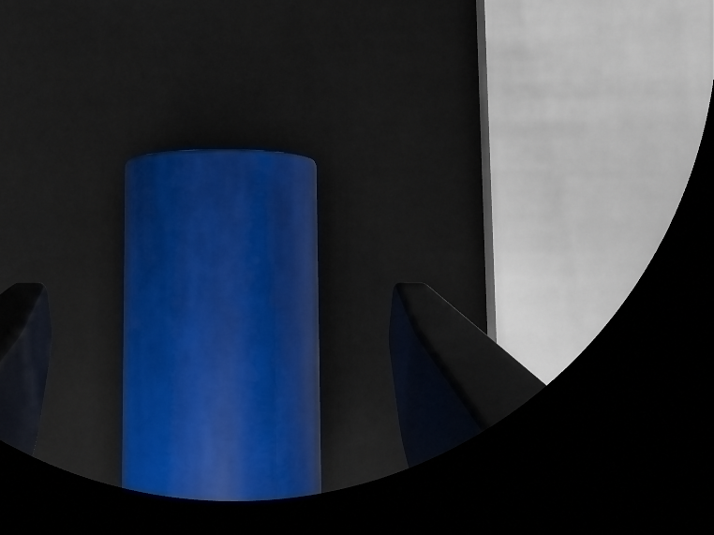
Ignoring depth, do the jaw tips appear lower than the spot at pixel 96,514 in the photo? No.
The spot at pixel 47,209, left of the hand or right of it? Left.
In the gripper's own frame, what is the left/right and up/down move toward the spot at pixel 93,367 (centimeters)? 2.5 centimeters to the left, 3.6 centimeters down.
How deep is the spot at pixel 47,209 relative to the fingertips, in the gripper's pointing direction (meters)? 0.049 meters.
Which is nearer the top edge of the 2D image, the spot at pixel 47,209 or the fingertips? The spot at pixel 47,209.
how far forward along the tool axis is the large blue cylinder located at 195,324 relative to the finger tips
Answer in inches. 0.4 inches.
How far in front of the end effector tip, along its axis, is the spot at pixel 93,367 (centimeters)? 3.2 centimeters.
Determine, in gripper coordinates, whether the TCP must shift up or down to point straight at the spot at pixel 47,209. Down.
